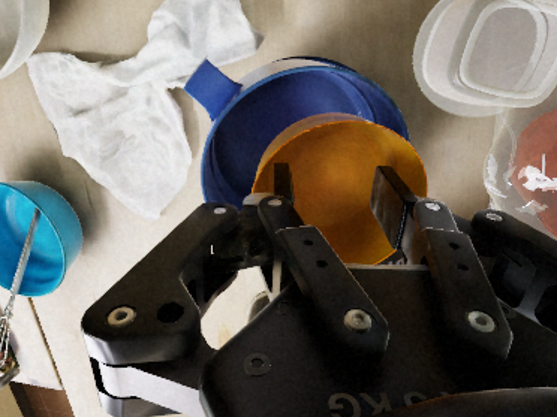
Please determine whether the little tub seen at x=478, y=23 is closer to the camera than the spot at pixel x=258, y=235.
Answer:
no
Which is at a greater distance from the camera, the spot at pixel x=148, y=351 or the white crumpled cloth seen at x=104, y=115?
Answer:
white crumpled cloth seen at x=104, y=115
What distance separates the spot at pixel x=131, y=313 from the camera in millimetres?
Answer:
76
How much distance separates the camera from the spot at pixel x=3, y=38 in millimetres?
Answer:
269
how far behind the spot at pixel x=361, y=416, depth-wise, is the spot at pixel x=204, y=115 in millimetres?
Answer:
205
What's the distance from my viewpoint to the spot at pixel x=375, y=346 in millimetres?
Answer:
69
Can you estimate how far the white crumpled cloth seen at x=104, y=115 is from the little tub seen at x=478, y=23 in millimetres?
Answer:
264
